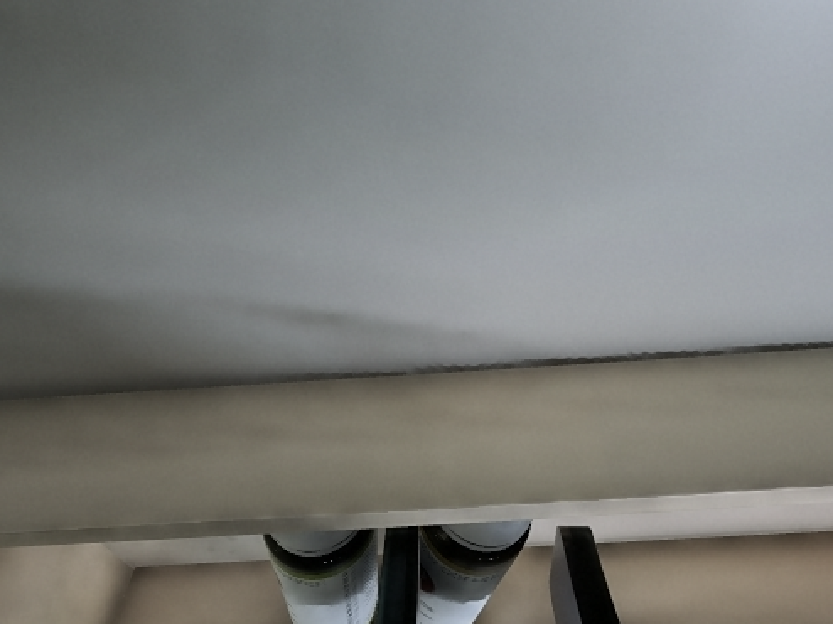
How far is the spot at (x=808, y=572) displaced sideways from the gripper fingers?
A) 10 centimeters to the right B) 10 centimeters to the left
A)
Would the spot at (x=808, y=572) remain out ahead of the end effector after it moves 3 centimeters forward?
A) Yes B) No
B)
